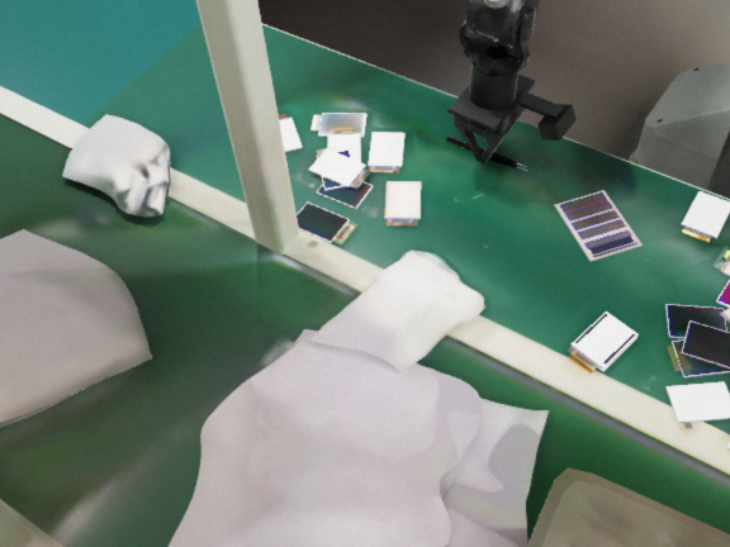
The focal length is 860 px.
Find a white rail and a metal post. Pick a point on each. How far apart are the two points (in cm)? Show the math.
White rail: at (518, 352), depth ≈ 97.1 cm
Metal post: at (250, 147), depth ≈ 93.9 cm
Difference in the image plane ≈ 37.4 cm
Depth difference = 97.1 - 93.9 = 3.2 cm
Distance = √(difference in the image plane² + depth difference²) = √(37.4² + 3.2²) = 37.5 cm
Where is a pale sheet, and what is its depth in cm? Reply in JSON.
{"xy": [44, 309], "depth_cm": 101.8}
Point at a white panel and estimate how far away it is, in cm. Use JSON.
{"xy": [380, 157], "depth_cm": 116.7}
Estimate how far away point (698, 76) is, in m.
1.76
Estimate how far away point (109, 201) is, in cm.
116.2
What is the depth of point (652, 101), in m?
2.26
